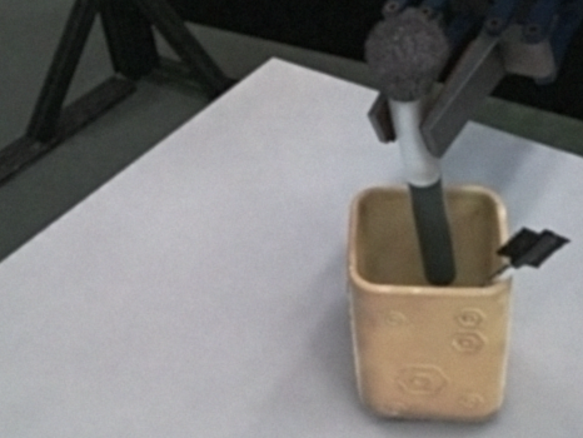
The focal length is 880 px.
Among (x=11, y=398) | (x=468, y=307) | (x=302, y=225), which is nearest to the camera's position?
(x=468, y=307)

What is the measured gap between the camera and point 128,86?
204.6 cm

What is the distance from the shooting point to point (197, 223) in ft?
2.180

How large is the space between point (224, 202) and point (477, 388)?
0.260 meters

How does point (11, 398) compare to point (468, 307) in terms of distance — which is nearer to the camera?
point (468, 307)

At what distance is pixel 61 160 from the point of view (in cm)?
188.9

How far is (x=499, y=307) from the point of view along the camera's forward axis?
45.2 centimetres

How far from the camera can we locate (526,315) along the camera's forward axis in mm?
573

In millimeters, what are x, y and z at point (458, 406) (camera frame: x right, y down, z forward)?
(89, 101, 505)

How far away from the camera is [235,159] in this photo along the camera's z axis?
71.8 cm

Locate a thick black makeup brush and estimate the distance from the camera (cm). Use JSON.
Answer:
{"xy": [422, 50], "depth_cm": 37.4}

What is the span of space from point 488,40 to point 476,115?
1.488 meters

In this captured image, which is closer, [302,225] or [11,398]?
[11,398]

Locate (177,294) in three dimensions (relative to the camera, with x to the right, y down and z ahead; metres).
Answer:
(-0.080, 0.052, 0.611)

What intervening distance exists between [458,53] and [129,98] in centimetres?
75.5

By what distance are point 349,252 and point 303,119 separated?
29.9 centimetres

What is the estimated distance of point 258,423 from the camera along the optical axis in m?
0.529

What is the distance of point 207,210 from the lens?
2.212ft
